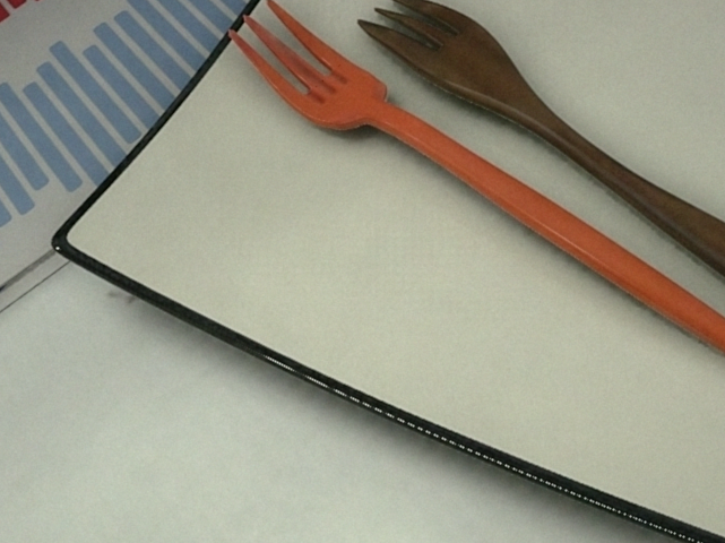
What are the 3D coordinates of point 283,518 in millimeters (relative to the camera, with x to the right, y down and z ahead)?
(-20, 62, 221)

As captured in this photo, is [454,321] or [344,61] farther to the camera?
[344,61]

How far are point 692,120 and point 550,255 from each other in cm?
5.7

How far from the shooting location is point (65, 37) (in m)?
0.317

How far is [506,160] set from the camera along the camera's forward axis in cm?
25.2

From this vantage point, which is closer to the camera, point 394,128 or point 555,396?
point 555,396

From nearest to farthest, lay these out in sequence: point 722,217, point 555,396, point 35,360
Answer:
point 555,396 → point 722,217 → point 35,360

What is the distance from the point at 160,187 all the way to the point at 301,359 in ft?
0.229

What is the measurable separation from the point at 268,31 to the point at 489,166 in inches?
3.33

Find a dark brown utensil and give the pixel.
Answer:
(494, 89)

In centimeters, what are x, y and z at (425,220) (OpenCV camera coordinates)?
(1.7, -1.4, 24.5)

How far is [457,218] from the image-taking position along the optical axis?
0.799 ft

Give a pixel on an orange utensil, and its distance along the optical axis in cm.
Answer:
[351,105], 26.1 cm

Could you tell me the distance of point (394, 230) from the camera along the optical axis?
0.800 ft

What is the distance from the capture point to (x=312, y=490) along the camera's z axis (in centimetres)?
22.3

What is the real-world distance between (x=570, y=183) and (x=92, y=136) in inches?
6.02

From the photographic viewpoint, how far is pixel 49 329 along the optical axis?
259mm

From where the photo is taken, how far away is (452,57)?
25.8cm

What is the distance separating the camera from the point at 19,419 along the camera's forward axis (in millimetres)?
246
